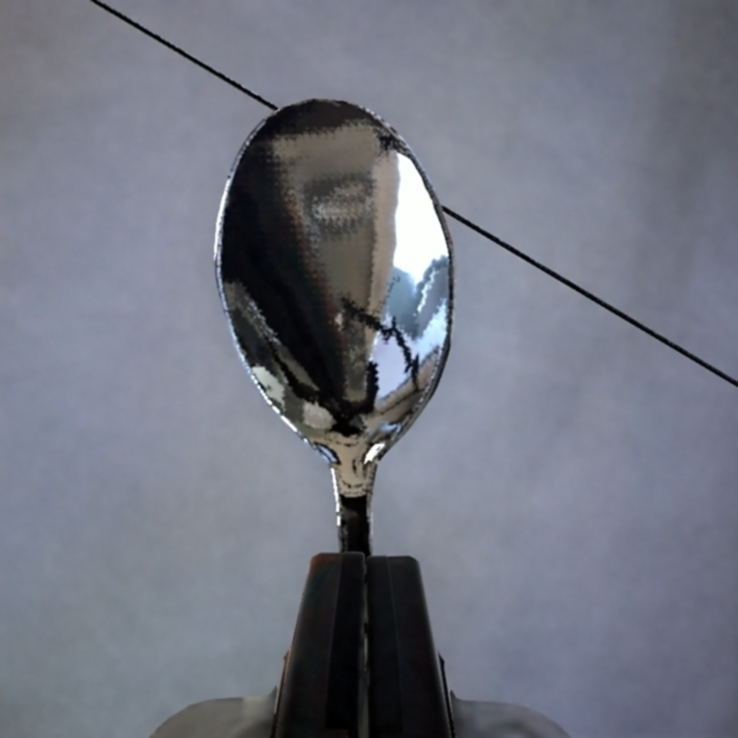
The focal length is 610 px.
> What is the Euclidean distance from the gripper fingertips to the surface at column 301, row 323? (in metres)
The gap between the jaw tips and the surface at column 301, row 323 is about 0.047 m.
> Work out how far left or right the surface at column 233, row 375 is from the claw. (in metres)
In the left-right direction, the surface at column 233, row 375 is displaced from the claw by 0.039 m left.
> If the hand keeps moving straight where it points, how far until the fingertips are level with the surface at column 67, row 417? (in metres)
Along the tool axis, the surface at column 67, row 417 sits beyond the tool tip by 0.094 m.
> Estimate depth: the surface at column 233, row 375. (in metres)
The estimated depth of the surface at column 233, row 375 from the camera is 0.179 m.
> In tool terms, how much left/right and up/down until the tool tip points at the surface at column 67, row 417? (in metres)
The alignment correction needed for the surface at column 67, row 417 in the gripper's frame is 0.088 m left and 0.006 m up.
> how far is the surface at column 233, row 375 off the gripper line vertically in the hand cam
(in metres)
Relative to where the jaws point in the wrist view, the surface at column 233, row 375 is 0.018 m up.
